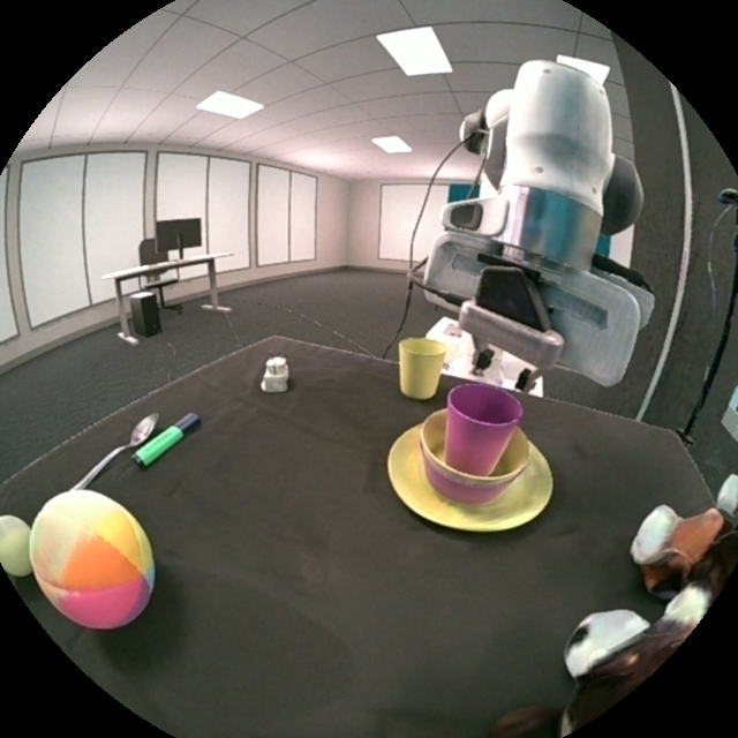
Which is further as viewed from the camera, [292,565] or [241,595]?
[292,565]

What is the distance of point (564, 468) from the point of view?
0.301 metres

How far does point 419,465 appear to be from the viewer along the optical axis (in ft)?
1.042

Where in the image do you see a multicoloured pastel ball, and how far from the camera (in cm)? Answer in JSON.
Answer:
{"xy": [117, 570], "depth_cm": 9.9}

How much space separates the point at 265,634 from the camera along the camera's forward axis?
13.6 centimetres

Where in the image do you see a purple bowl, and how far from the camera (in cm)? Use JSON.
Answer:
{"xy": [479, 496], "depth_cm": 24.1}

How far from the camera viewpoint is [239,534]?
0.219 meters

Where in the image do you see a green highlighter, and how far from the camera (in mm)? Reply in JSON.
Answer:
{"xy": [156, 447], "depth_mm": 289}

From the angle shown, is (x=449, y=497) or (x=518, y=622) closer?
(x=518, y=622)

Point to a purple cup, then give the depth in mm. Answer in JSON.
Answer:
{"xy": [490, 419], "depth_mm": 298}

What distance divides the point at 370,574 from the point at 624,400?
158.1 centimetres

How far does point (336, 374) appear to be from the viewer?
0.534 metres

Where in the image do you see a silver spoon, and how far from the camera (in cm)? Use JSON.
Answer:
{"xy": [148, 424], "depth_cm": 33.2}

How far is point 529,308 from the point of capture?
18.0 cm

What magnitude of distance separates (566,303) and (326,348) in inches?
20.97

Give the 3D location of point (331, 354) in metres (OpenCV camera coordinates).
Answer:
(-0.081, -0.031, 0.620)

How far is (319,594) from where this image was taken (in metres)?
0.176

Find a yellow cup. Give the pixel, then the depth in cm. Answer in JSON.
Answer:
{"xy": [426, 370], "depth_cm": 42.4}

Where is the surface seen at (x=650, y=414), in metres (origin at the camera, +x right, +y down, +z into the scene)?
(1.271, 0.205, 0.837)

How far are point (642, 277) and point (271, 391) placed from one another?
0.500 m

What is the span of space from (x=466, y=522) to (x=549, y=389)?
184.8 centimetres

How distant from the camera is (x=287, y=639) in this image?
0.136 meters

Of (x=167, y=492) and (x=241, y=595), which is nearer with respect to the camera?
(x=241, y=595)
